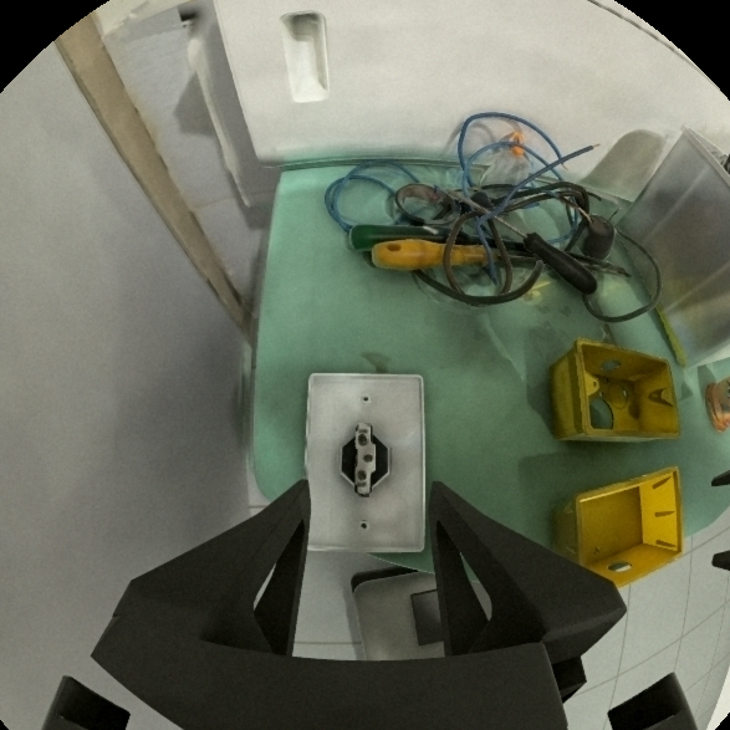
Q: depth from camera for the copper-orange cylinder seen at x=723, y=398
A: I'd say 19.6 cm.
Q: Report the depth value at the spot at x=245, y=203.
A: I'd estimate 64.3 cm.
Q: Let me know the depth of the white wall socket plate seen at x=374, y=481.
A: Its depth is about 18.8 cm.
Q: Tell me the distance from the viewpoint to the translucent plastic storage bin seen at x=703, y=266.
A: It's 17.8 cm away.
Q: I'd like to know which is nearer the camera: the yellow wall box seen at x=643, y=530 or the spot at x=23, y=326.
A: I'd say the yellow wall box seen at x=643, y=530.
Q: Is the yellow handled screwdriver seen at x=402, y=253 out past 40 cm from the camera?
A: No
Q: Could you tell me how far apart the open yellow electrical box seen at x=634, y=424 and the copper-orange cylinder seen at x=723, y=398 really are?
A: They're about 14.5 cm apart.
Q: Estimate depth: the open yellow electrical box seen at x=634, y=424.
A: The camera is 21.3 cm from the open yellow electrical box seen at x=634, y=424.
